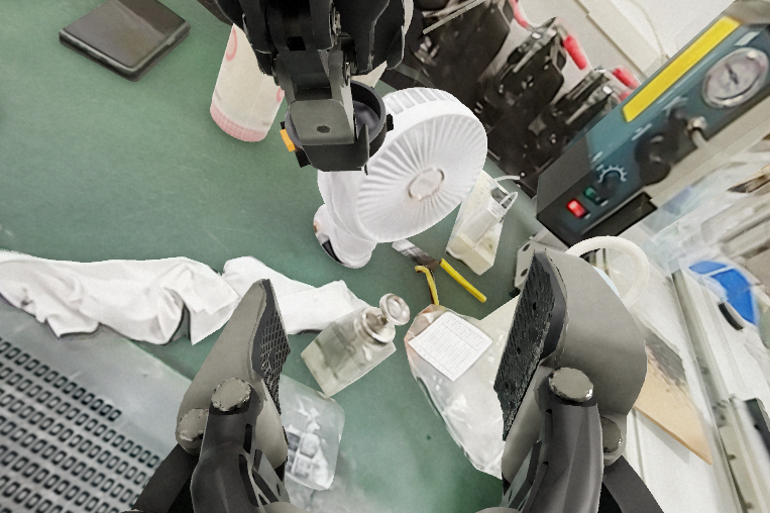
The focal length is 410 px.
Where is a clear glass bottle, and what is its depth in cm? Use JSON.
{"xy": [335, 349], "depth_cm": 33.7}
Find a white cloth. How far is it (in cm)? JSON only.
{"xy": [27, 283], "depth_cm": 27.3}
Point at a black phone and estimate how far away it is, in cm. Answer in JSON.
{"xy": [120, 34], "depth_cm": 44.6}
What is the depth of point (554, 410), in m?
0.07
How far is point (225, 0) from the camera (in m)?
0.11
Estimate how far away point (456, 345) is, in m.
0.44
